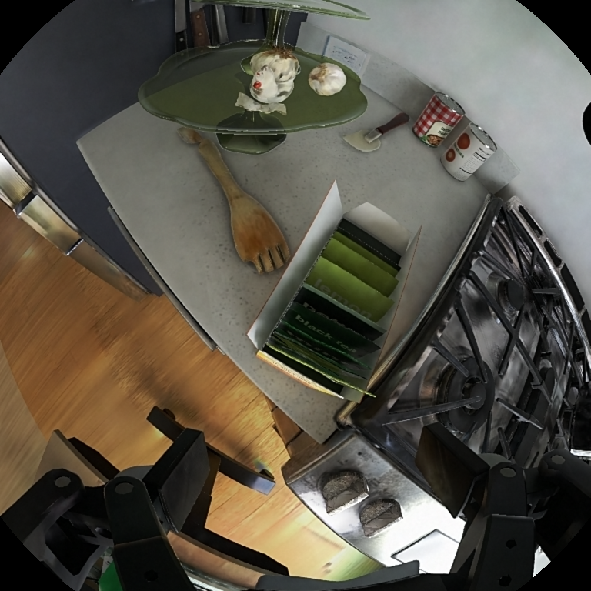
delta to the wooden utensil at column 258, row 223 (gripper frame) ... Left by 5.4 cm, then up by 14.9 cm, then forward by 20.4 cm
in-plane offset from the tool axis to pixel column 185, row 216 ... Left by 15.1 cm, then up by 16.4 cm
the range knob at column 372, row 519 horizontal side vs hand ... Right
EE vertical move in image to aim at the range knob at column 372, row 519 ... Down
required lateral move for the stovetop at column 390, row 389 ... Right
hand lateral shift for pixel column 336, row 412 ... Right by 3.9 cm
